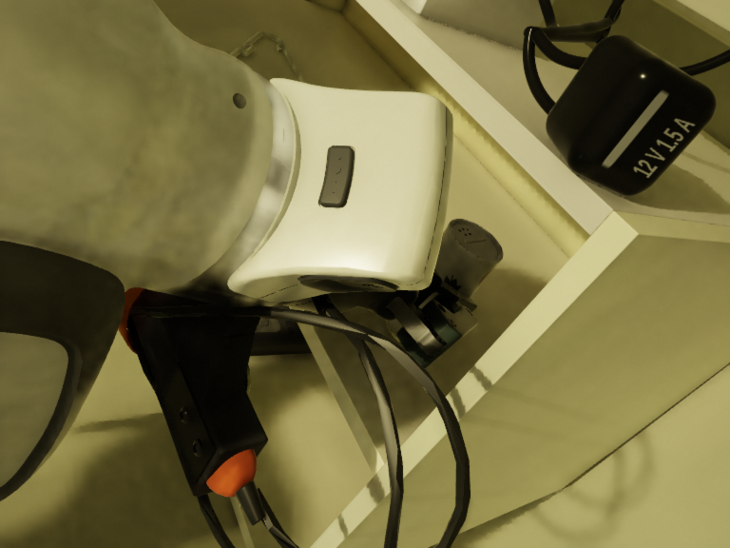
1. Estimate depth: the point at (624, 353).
Roughly 316 mm.
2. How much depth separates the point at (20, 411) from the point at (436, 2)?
Roughly 161 mm.
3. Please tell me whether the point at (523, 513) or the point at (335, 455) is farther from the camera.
The point at (523, 513).
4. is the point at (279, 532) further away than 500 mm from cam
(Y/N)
N.
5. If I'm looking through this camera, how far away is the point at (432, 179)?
Roughly 175 mm.
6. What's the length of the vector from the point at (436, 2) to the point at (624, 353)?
Roughly 224 mm.
